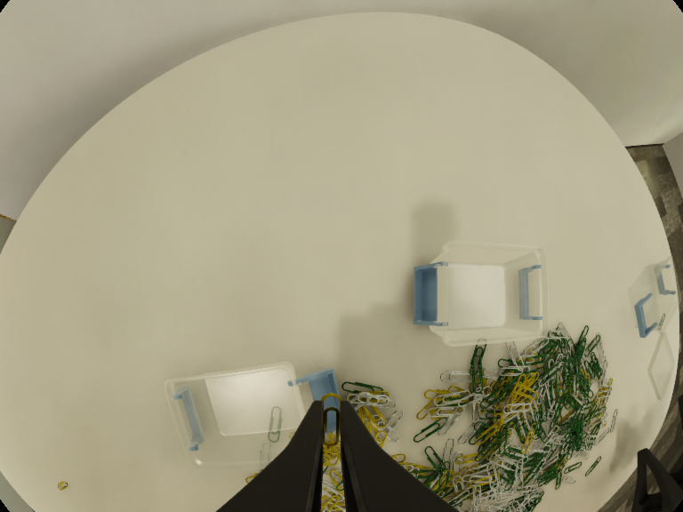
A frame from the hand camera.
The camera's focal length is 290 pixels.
**Distance, the yellow clip seen at [333, 409] to the surface at [437, 468]? (in mm)**
I get 146 mm.

**Distance, the surface at [526, 460] to the clear box seen at [651, 292]? (in mm)**
I get 206 mm.

**Distance, the surface at [437, 476] to the surface at [540, 465]? (in mm)**
I get 112 mm.

**Distance, the surface at [487, 464] to the surface at [313, 441]? (in mm)**
I get 201 mm.

**Which has the larger distance to the camera, the clear box seen at [651, 292] or the yellow clip seen at [333, 409]?**
The more distant is the clear box.

**Would you say the surface at [426, 305] sits under 310 mm away from the camera? Reply YES or NO.**
YES

**Let me know how far beyond the surface at [313, 441] the surface at [526, 460] sits along the viewing direction. (in mm)**
That's about 106 mm.

**How far into the scene is the surface at [437, 468], counting from the camera? (in mm)**
Around 167 mm.

